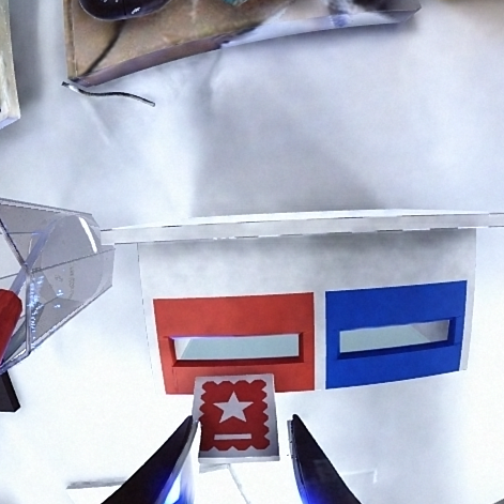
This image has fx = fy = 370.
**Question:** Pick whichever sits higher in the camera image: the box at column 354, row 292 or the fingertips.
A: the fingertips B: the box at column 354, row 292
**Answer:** B: the box at column 354, row 292

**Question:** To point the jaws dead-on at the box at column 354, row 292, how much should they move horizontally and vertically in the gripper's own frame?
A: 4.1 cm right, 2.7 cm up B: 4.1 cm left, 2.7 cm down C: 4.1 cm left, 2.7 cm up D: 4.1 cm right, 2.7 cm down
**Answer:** A: 4.1 cm right, 2.7 cm up

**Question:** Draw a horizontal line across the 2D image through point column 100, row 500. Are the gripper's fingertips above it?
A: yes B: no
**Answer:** A: yes

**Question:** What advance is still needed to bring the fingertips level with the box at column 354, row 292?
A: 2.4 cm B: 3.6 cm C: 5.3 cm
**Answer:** B: 3.6 cm

